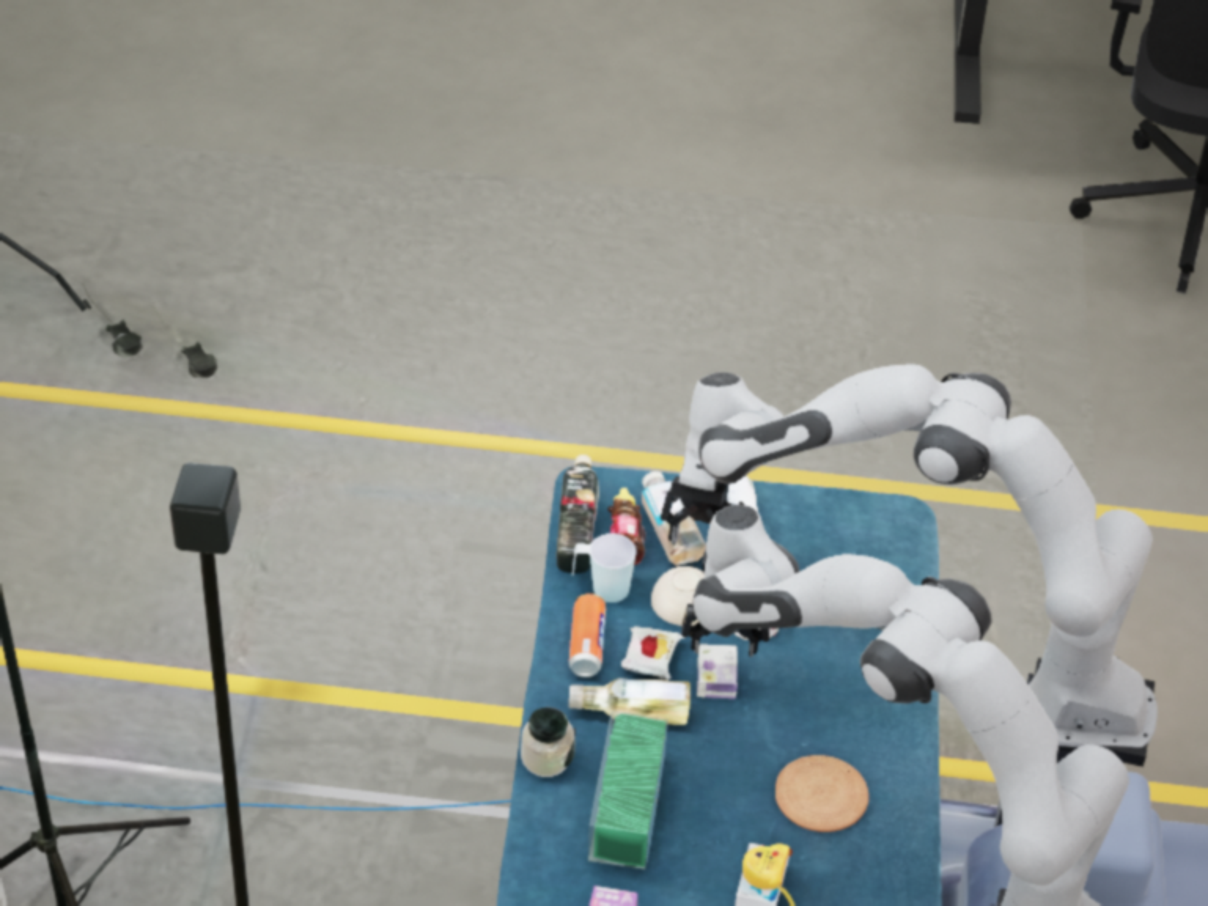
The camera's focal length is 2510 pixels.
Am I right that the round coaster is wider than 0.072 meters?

Yes

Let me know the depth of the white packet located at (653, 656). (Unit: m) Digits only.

4.32

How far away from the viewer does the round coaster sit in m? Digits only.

4.13

